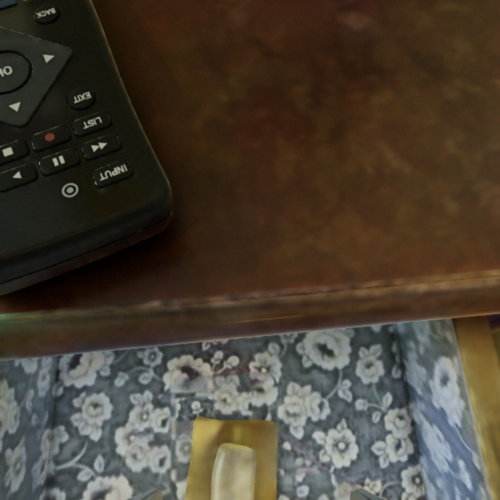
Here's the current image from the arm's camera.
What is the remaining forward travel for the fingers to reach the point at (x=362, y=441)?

4.9 cm

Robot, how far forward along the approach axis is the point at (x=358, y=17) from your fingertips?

8.3 cm

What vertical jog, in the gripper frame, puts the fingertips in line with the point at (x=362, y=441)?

2.3 cm down

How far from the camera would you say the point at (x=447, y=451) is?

17.6 cm

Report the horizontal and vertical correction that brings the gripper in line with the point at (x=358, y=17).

3.6 cm right; 13.6 cm up

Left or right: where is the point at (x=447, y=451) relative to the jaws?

right

